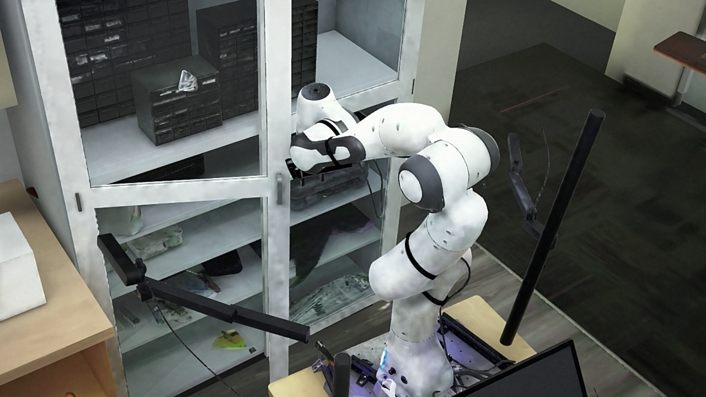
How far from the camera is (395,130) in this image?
1565 mm

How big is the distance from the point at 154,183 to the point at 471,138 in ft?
3.161

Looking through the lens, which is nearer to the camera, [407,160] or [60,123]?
[407,160]

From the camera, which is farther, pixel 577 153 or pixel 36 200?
pixel 36 200

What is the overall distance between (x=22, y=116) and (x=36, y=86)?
0.307 m

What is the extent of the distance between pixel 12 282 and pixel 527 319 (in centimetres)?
221.0

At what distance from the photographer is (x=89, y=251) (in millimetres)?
2207

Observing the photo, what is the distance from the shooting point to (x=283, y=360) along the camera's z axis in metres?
2.641

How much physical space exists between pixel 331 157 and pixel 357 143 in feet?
0.296

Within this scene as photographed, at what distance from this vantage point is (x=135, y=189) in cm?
210.5

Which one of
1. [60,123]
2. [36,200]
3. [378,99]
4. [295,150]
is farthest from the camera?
[378,99]

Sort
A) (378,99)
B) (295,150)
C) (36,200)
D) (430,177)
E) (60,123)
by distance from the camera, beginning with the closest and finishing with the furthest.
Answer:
(430,177), (295,150), (60,123), (36,200), (378,99)

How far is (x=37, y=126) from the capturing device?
2.043m

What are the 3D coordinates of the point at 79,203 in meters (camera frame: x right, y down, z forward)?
(-0.730, 0.013, 2.092)

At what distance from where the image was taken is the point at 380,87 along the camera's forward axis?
2.588m

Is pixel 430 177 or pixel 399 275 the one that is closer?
pixel 430 177

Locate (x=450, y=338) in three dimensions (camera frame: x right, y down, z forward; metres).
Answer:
(0.261, 0.376, 2.102)

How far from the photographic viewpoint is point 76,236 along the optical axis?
7.110 feet

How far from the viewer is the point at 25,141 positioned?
2.251 m

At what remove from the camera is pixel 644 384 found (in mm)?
3187

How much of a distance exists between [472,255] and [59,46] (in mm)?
2387

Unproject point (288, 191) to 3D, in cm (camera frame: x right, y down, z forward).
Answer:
(-18.0, -2.1, 220.3)

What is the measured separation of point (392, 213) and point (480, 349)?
3.336 feet
